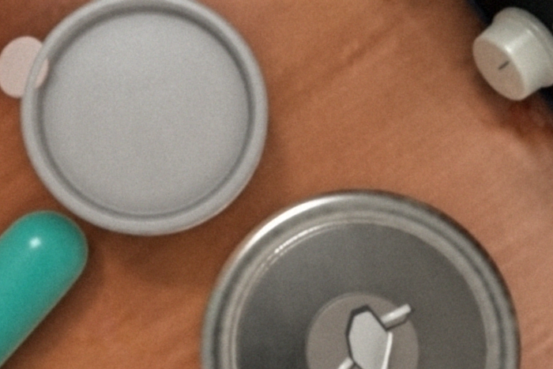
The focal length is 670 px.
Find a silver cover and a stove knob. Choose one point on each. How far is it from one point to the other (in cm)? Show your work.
Silver cover: pixel (367, 328), depth ~ 20.8 cm
Stove knob: pixel (512, 54), depth ~ 18.7 cm
Difference across the image ~ 8.8 cm
Depth difference = 20.8 - 18.7 = 2.1 cm
Straight-line distance = sqrt(difference across the image**2 + depth difference**2) = sqrt(8.8**2 + 2.1**2) = 9.0 cm
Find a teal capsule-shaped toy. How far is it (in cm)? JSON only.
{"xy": [9, 310], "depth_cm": 18.8}
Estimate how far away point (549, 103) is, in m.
0.209
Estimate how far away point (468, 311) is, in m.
0.212
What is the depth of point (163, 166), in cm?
18.3
